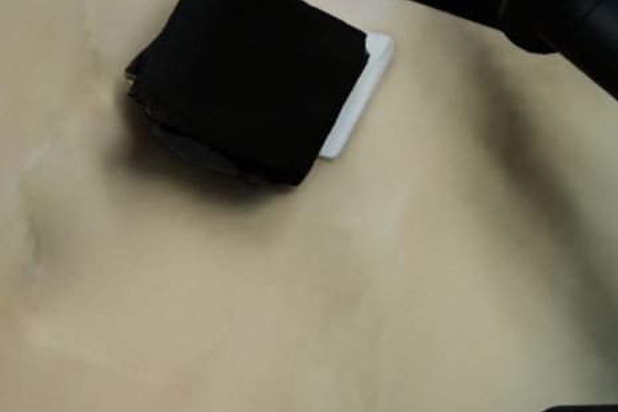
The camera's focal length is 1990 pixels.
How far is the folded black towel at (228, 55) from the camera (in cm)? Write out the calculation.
True size ≈ 17.1 cm
Opposite edges: (172, 23), (330, 114)
Size in pixels = sqrt((330 - 172)^2 + (114 - 23)^2) = 182 px
Depth = focal length * true size / size in pixels = 1990 * 17.1 / 182 = 187.0 cm
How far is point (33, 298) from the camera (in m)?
1.86
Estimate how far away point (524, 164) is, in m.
1.97
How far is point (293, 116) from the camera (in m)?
1.86
